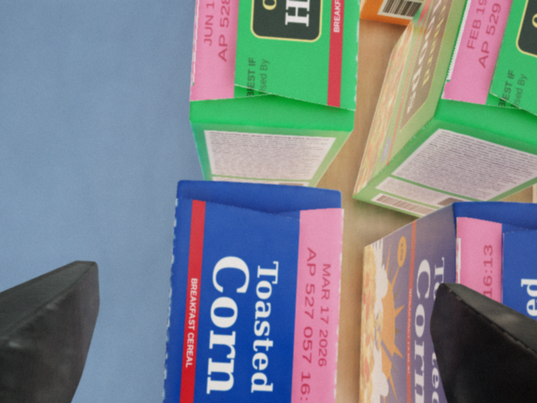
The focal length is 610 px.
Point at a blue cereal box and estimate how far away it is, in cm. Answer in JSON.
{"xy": [250, 260], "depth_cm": 15.6}
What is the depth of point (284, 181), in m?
0.228
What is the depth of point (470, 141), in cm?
17.3
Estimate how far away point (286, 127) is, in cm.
16.1
